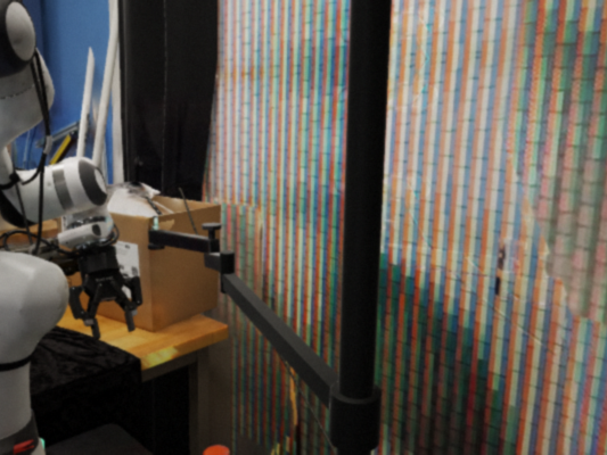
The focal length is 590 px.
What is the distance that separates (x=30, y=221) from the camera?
1.046 meters

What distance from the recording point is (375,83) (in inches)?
18.63

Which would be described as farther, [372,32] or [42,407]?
[42,407]

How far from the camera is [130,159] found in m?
2.082

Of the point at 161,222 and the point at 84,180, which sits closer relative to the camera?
the point at 84,180

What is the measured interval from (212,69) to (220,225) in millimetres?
977

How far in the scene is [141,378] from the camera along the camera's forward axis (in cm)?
139.9

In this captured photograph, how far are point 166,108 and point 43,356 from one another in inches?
35.30

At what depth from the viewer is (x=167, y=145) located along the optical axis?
1.952 meters

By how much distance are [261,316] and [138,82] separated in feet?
4.680

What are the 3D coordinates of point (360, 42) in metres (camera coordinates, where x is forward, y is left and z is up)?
(0.468, -0.045, 0.147)

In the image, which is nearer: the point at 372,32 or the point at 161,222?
the point at 372,32

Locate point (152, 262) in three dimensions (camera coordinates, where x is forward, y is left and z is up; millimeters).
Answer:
(1511, 390, -89)

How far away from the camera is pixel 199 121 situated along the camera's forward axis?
6.246ft

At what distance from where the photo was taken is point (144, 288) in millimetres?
1533

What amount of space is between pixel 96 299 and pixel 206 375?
0.600 m

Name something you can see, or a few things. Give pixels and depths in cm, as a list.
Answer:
- long white tube (84, 129): 249.0 cm
- metal stand (360, 405): 52.4 cm

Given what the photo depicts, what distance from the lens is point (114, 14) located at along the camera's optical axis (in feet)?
7.179
